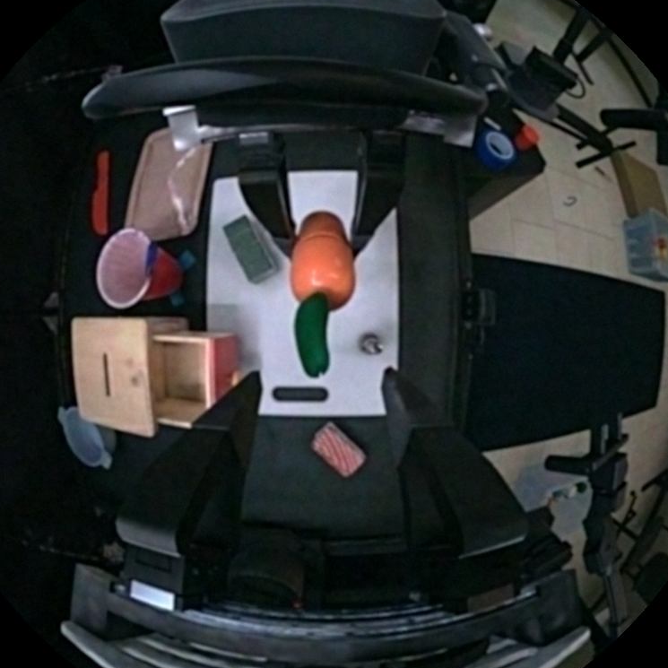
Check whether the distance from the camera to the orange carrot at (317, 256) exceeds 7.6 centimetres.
yes
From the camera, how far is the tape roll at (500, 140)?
Roughly 55 centimetres from the viewpoint.
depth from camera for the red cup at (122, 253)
The red cup at (122, 253) sits about 30 centimetres away.
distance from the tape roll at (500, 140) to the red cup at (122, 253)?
~86 centimetres
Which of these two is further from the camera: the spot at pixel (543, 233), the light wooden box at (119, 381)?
The spot at pixel (543, 233) is the more distant one.
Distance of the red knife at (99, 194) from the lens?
Approximately 38 centimetres.
